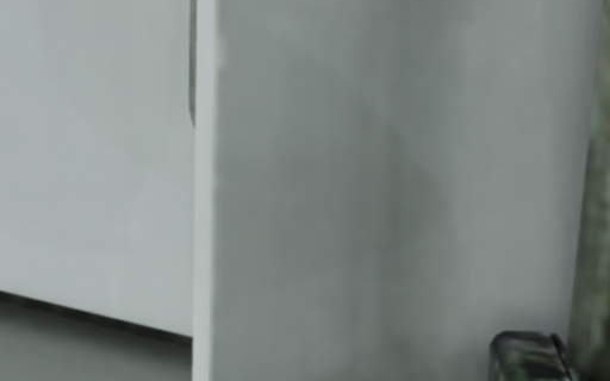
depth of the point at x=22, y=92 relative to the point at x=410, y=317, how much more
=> 30 centimetres
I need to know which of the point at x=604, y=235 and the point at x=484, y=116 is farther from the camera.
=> the point at x=484, y=116
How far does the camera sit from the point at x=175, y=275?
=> 47 centimetres
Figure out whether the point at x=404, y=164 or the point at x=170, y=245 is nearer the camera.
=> the point at x=404, y=164
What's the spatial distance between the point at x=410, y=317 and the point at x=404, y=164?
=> 2 centimetres
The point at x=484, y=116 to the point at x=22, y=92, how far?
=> 32 centimetres
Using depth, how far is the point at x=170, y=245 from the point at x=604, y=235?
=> 33 centimetres
